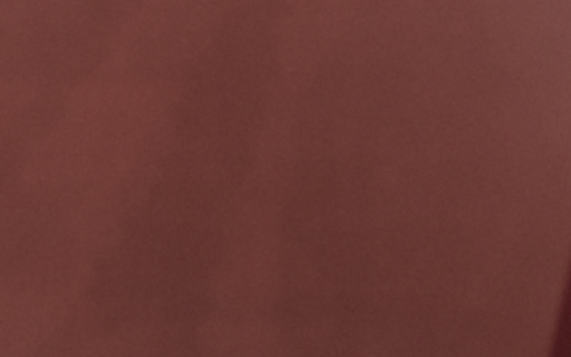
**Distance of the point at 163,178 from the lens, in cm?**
Around 6.2 cm.

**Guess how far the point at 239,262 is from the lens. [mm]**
I'd say 65 mm.

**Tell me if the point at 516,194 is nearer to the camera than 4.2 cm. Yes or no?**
No.

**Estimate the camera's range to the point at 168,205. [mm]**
It's about 63 mm away.

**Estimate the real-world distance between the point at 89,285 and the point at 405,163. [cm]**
It's about 1.8 cm.

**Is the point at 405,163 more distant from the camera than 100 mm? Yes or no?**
No.

